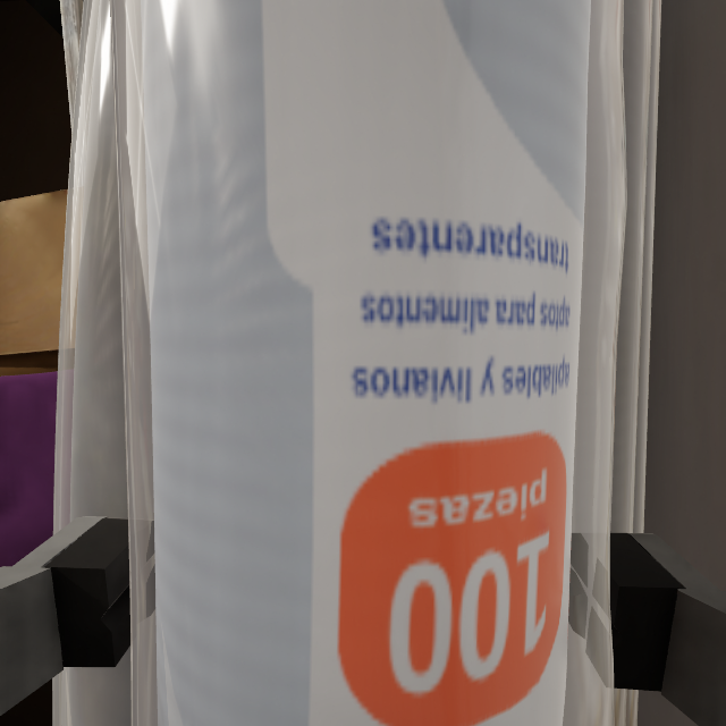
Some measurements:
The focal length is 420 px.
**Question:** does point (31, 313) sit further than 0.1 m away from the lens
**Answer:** yes

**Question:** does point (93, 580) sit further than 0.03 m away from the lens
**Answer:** yes

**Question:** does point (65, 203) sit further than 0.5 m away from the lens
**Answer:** no

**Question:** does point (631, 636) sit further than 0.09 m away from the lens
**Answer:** no

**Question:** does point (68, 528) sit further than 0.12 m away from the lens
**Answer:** no

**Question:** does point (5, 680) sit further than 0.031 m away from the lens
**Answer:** yes

